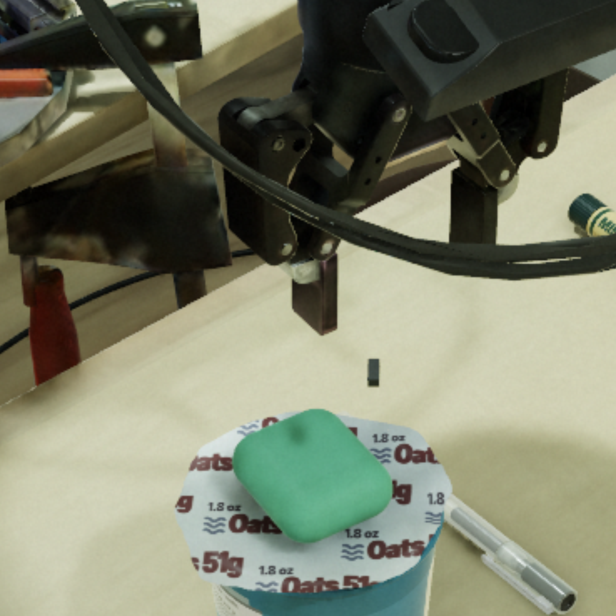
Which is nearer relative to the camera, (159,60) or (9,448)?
(9,448)

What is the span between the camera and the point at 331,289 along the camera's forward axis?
0.893 meters

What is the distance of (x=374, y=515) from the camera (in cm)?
82.4

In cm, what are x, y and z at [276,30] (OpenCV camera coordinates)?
(-1.6, -13.9, 119.1)

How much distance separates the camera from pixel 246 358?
1.045 m

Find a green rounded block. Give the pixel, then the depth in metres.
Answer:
[311, 459], 0.826 metres

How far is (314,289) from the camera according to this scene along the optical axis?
2.942ft

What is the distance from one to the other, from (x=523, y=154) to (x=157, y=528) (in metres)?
0.209

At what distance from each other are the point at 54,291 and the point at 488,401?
26.2 centimetres

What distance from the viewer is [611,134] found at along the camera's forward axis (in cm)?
117.9

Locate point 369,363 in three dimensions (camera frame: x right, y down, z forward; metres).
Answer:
(0.020, 0.018, 0.790)

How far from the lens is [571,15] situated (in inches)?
29.81

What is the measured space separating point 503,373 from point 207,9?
0.900 feet

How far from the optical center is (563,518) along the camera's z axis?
0.957 m

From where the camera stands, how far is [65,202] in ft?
3.768

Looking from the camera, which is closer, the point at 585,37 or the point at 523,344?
the point at 585,37

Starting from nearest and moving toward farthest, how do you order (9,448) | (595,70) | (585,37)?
(585,37)
(9,448)
(595,70)

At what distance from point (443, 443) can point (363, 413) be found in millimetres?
39
